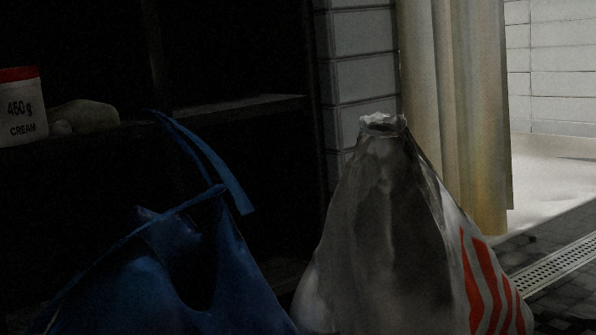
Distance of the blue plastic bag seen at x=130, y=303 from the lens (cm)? Approx. 62.8 centimetres.
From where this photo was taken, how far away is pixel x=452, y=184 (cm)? Approx. 101.8 centimetres.
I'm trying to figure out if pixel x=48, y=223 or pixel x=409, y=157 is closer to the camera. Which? Pixel x=409, y=157.
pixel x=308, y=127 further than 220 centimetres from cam No.
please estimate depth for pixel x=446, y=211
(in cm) Approx. 68.6 centimetres.
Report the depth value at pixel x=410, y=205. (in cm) Approx. 65.0 centimetres.
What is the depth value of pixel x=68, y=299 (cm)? Approx. 64.5 centimetres.
